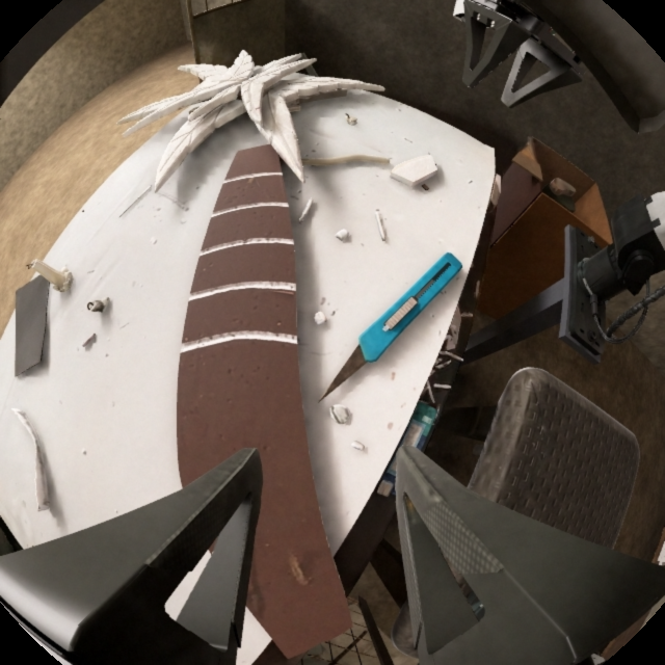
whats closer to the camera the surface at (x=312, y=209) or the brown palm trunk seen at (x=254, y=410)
the brown palm trunk seen at (x=254, y=410)
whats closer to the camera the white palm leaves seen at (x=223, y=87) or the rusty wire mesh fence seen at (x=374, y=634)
the white palm leaves
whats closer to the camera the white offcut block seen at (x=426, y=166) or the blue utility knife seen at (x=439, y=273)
the blue utility knife
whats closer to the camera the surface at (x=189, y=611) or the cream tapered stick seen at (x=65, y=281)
the surface at (x=189, y=611)
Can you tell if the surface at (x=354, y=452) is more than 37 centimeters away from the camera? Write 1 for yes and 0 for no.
0
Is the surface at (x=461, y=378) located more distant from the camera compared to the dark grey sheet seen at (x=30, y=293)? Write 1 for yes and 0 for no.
1
